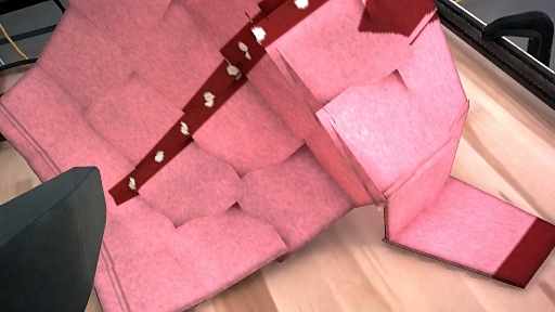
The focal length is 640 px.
The photo places the surface at [530, 148] at a depth of 58 cm.
From where the picture was taken, the surface at [469, 139] is about 60 cm away.
The camera is separated from the surface at [36, 107] by 58 cm.
The camera sees the surface at [429, 131] at a depth of 46 cm.
As far as I can tell, the surface at [176, 145] is 55 cm from the camera.
